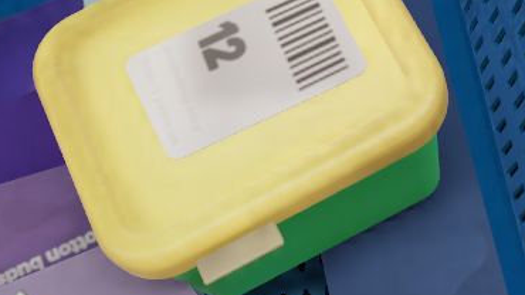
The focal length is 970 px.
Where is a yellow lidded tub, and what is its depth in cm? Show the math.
Position in the image: (162, 136)
Opposite edges: (78, 193), (412, 17)
Span in the image = √((412 - 78)² + (193 - 17)²) = 378 px
True span ≈ 8.5 cm
Depth = focal length · true span / span in the image = 970 · 8.5 / 378 = 21.8 cm
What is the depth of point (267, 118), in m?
0.22
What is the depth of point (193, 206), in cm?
21.4
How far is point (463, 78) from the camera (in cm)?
32.4
